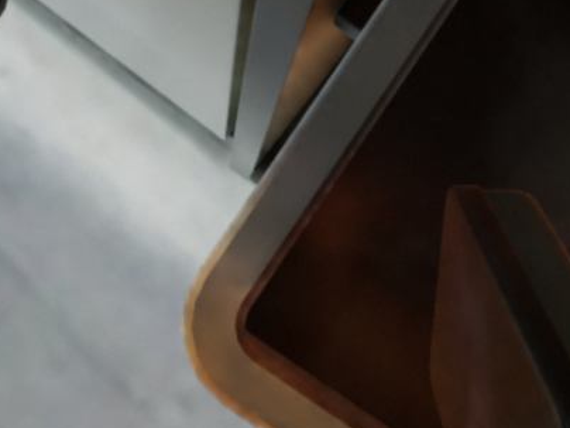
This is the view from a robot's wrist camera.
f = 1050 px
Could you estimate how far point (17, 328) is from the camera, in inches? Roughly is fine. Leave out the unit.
17
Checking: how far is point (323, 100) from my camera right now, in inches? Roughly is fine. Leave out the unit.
4
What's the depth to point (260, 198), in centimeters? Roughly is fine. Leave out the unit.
10
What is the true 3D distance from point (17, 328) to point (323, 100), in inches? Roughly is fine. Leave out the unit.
14
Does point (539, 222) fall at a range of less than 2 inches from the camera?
no
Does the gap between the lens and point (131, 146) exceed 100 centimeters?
no
